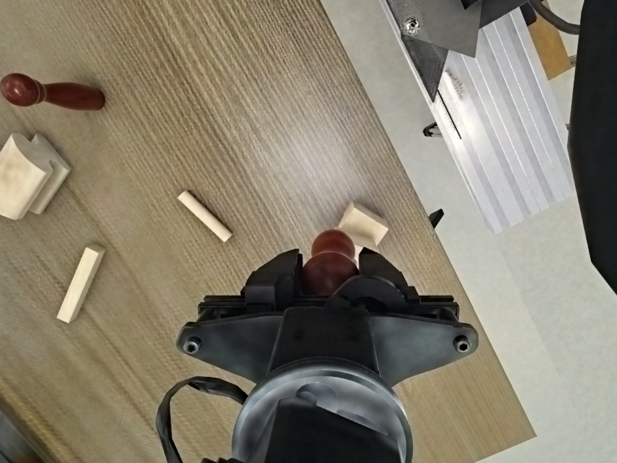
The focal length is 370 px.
**Question:** Does the robot need to move its hand up or down, as its camera sees things, to point at the wooden block at column 29, row 180?
**Answer:** up

**Question:** The dark red wooden pin at column 27, row 92 — how far ahead of the fingertips along the approach axis? Measure in m.
**Answer:** 0.037

**Question:** You're looking through the wrist camera. How would you move to aim straight at the dark red wooden pin at column 27, row 92? Measure in m. Positive means right and down.
**Answer:** (-0.166, -0.089)

